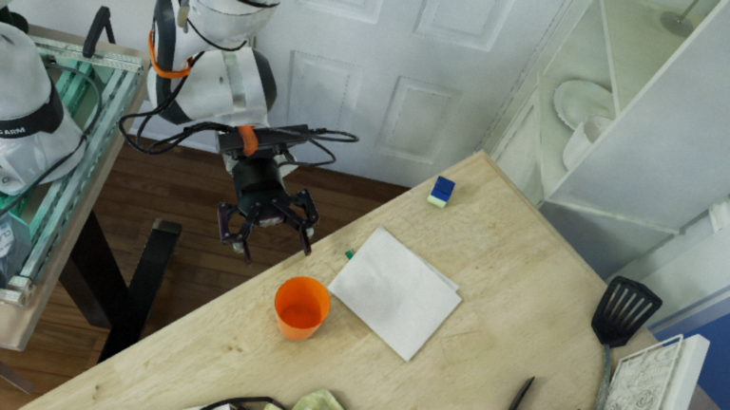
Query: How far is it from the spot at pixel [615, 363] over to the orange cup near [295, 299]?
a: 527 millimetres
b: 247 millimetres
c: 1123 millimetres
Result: a
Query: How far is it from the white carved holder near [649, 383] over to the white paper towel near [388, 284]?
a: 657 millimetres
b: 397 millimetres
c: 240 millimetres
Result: b
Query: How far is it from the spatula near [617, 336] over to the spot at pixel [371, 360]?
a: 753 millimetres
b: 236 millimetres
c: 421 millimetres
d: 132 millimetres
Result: c
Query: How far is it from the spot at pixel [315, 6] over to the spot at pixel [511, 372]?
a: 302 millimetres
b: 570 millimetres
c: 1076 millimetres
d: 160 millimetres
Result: c
